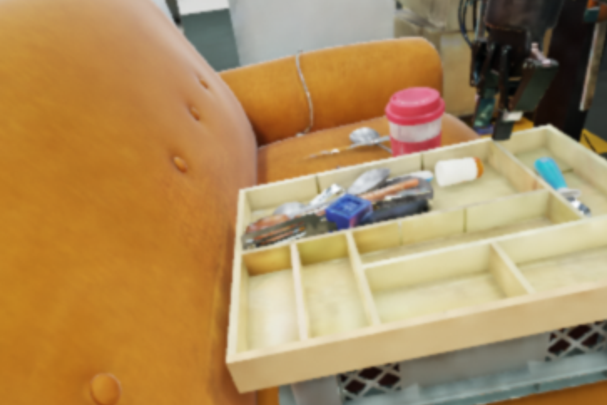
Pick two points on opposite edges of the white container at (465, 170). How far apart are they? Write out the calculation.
Real span ≈ 6.0 cm
Edges: (436, 174), (483, 168)
Span in pixels = √((483 - 436)² + (174 - 168)²) = 47 px
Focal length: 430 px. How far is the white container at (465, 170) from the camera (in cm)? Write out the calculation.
Depth = focal length · real span / span in pixels = 430 · 6.0 / 47 = 54.9 cm
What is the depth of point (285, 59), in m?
1.140
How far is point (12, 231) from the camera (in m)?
0.299
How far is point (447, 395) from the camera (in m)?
0.436
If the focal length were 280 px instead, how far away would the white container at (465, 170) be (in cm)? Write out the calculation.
Depth = focal length · real span / span in pixels = 280 · 6.0 / 47 = 35.7 cm
